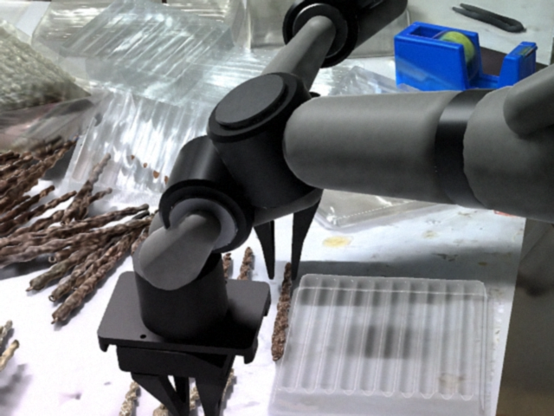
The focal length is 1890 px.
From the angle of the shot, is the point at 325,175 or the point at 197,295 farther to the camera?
the point at 197,295

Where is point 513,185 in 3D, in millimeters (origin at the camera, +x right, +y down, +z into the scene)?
(119, -12, 948)

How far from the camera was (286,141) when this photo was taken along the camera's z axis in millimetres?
1072

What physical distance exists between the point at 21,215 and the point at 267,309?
0.412m

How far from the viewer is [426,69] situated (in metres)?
1.799

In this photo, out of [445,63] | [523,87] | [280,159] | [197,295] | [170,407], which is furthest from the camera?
[445,63]

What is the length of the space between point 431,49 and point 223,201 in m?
0.706

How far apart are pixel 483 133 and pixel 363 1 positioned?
0.479 m

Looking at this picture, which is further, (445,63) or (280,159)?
(445,63)

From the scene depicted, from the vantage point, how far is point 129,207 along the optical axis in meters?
1.596

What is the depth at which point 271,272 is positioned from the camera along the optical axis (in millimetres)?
1486

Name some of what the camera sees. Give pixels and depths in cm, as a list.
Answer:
- black thread snips [481, 15]: 206.9 cm

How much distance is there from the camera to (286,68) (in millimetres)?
1429

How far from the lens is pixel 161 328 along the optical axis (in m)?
1.194

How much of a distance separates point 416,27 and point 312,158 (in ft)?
2.581

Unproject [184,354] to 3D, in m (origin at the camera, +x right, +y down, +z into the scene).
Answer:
(-0.059, 0.093, 1.201)

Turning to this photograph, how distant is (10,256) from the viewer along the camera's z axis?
1.525 meters

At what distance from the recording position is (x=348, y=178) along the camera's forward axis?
1.043m
